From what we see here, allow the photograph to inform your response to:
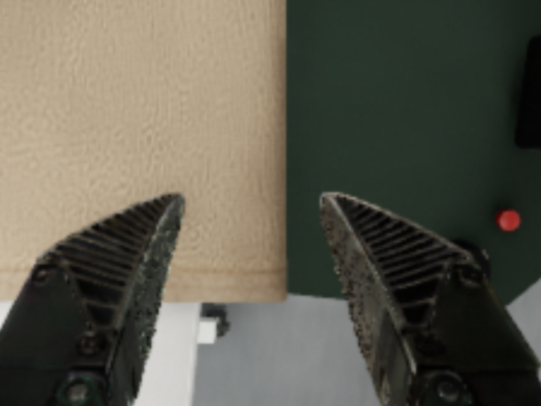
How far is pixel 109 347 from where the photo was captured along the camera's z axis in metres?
0.100

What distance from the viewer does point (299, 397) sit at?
41.81 inches

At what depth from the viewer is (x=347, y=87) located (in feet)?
2.128

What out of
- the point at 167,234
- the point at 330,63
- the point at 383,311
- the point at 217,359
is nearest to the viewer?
the point at 383,311

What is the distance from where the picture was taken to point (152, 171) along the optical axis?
18.6 centimetres

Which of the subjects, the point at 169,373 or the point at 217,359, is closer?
the point at 169,373

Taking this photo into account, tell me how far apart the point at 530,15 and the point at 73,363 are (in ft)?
2.370

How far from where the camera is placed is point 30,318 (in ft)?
0.347

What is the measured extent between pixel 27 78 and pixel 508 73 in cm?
63.8

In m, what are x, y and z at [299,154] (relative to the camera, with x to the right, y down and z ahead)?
(0.036, -0.065, 0.658)

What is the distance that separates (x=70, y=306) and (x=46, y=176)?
0.093 meters

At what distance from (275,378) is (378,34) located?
72.2 cm

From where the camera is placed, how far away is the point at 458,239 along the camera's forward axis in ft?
2.250

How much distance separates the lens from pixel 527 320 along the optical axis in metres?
1.061

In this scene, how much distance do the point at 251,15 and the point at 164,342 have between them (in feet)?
0.435

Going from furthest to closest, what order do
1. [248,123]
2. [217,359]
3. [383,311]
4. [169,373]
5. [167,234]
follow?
[217,359] > [169,373] > [248,123] > [167,234] > [383,311]

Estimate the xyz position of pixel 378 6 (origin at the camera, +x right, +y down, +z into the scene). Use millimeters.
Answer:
(139, -257, 635)

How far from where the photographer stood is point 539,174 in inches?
26.86

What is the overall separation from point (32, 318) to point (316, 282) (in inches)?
23.44

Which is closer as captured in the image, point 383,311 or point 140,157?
point 383,311

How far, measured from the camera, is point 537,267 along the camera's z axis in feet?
2.301

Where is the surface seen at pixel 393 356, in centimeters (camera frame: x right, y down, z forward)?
(2.6, 3.3, 11.2)

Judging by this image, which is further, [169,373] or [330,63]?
[330,63]
